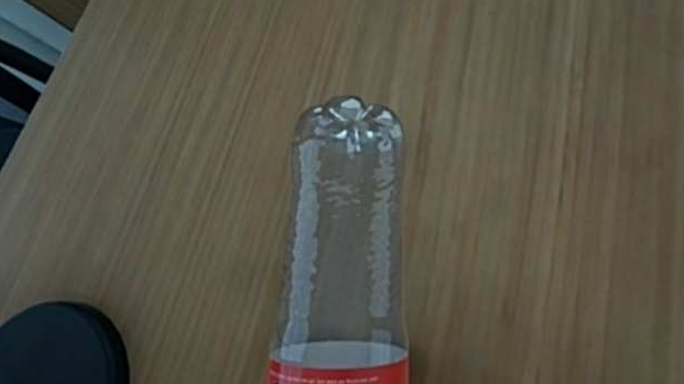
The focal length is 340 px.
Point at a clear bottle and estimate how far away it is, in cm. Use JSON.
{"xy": [357, 154], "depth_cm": 15.5}
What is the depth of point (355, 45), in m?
0.246
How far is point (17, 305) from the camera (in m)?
0.240
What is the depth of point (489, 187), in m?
0.201
